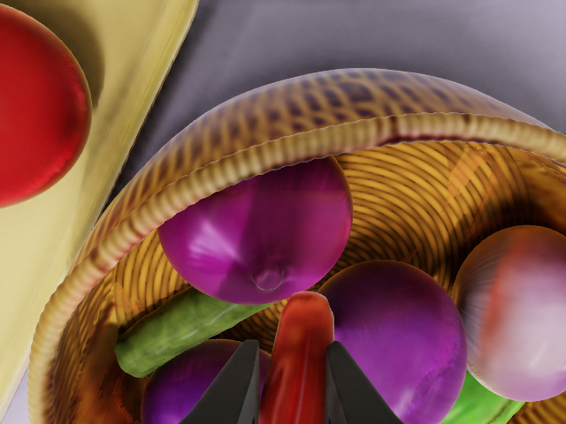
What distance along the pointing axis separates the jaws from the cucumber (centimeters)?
11.2
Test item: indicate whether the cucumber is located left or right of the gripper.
left
